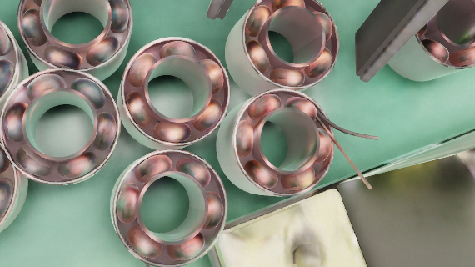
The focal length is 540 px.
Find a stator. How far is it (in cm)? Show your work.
Pixel: (313, 29)
Opposite edges: (225, 47), (339, 35)
Span in the image = sqrt((339 - 225)^2 + (47 - 35)^2) = 115 px
Physical span ≈ 5.3 cm
Depth = focal length * physical span / span in the image = 540 * 5.3 / 115 = 24.9 cm
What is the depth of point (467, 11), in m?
0.263
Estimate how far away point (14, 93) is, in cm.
20.5
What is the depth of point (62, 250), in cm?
22.8
